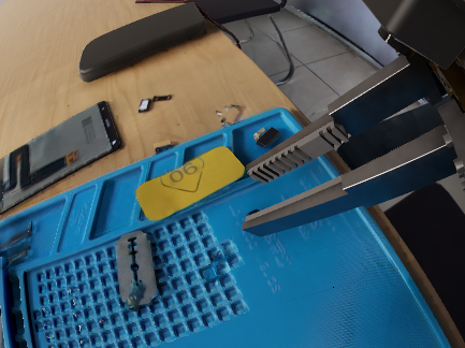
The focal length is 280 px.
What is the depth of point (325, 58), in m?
1.496
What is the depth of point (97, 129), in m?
0.211
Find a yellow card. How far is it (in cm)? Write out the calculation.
Location: (207, 168)
Opposite edges: (141, 207), (238, 161)
Size in the image = sqrt((238 - 141)^2 + (207 - 161)^2) = 107 px
True size: about 6.5 cm
Depth = focal length * true size / size in the image = 280 * 6.5 / 107 = 17.0 cm
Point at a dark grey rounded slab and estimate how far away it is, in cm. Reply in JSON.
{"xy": [180, 24], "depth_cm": 28.3}
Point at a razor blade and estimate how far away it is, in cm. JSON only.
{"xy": [126, 265], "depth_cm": 13.9}
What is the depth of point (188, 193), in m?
0.160
